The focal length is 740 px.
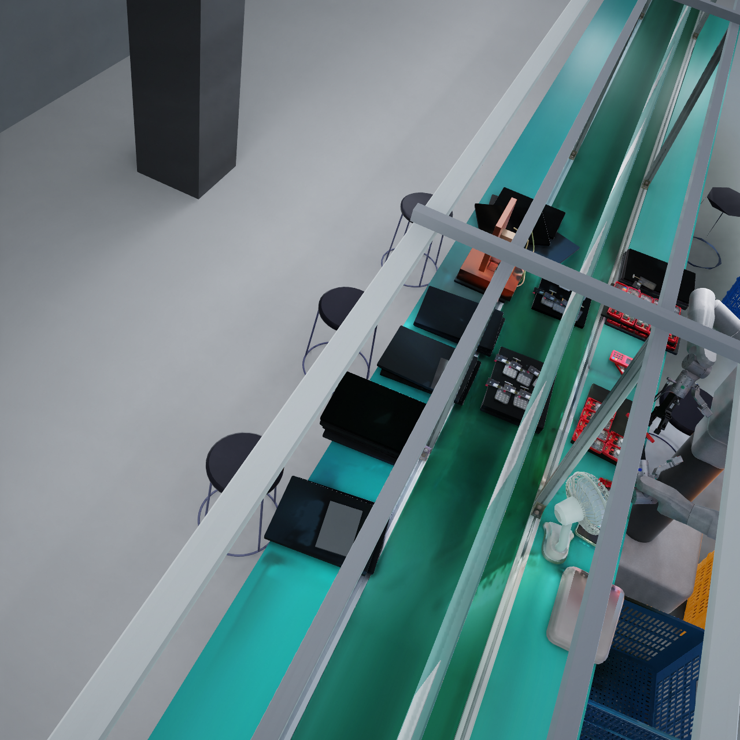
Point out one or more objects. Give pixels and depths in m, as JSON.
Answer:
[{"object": "blue crate", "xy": [676, 661], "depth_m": 2.992}, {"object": "aluminium post", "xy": [597, 424], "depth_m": 2.279}, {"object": "white desk fan", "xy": [581, 502], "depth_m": 2.389}, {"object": "black tray", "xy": [303, 511], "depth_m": 2.451}]

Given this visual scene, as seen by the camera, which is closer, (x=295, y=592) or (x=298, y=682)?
(x=298, y=682)

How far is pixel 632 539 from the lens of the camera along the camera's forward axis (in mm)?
3234

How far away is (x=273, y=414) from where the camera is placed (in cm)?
363.7

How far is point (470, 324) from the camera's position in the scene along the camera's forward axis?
1.840 m

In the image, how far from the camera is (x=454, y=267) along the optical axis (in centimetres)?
344.1

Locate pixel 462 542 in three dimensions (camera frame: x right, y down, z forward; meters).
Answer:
(0.315, 0.589, 2.521)

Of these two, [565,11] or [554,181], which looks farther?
[565,11]

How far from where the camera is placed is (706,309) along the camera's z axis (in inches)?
104.25

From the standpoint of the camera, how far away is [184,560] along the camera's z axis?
1.312 metres

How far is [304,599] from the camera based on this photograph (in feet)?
7.490

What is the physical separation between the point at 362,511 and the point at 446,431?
517 millimetres

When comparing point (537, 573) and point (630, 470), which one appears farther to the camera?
point (537, 573)

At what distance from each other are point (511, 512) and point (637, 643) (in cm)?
96.4

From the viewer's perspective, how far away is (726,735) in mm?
1288

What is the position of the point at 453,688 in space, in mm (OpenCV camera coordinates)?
(249, 949, 2198)

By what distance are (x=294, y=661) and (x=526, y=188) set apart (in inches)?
128.30

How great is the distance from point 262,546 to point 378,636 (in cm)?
104.1
